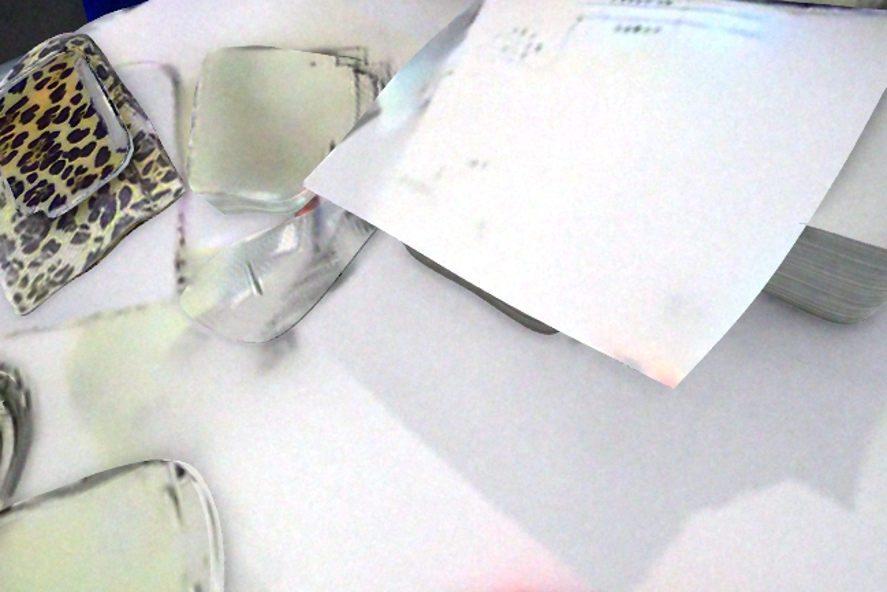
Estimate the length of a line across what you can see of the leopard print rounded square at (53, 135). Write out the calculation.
True size ≈ 11.5 cm
Opposite edges: (1, 165), (110, 105)
Size in the image = √((110 - 1)² + (165 - 105)²) = 124 px
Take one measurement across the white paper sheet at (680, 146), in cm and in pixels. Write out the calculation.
True size ≈ 21.6 cm
Opposite edges: (456, 17), (808, 220)
Size in the image = √((808 - 456)² + (220 - 17)²) = 406 px
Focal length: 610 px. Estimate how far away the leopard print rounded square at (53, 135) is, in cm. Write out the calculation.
Distance = focal length · true size / size in the image = 610 · 11.5 / 124 = 56.6 cm
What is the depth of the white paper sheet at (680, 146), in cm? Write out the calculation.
Distance = focal length · true size / size in the image = 610 · 21.6 / 406 = 32.5 cm
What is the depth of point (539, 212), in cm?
31.6
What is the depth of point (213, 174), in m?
0.473
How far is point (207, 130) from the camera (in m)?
0.496
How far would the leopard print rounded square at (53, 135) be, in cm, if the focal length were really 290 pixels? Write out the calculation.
Distance = focal length · true size / size in the image = 290 · 11.5 / 124 = 26.9 cm
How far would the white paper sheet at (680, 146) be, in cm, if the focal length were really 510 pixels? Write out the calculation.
Distance = focal length · true size / size in the image = 510 · 21.6 / 406 = 27.1 cm
